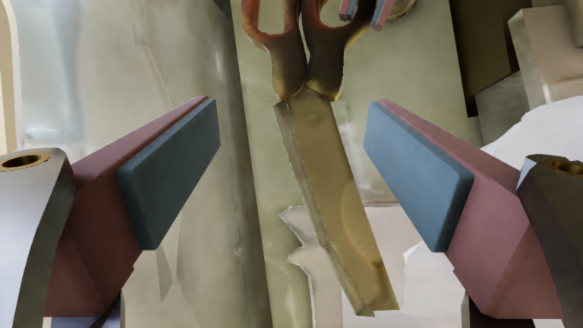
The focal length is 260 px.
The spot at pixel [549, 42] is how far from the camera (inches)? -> 6.4 in or so.
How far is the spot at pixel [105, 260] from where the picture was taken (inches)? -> The spot at pixel [105, 260] sits about 1.7 in away.
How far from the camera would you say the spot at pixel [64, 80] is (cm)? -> 17.2 cm from the camera.
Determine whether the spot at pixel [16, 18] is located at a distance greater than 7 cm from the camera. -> Yep
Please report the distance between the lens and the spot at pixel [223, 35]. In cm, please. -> Maybe 36.7 cm.
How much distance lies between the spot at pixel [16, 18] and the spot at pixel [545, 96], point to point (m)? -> Approximately 0.349 m.
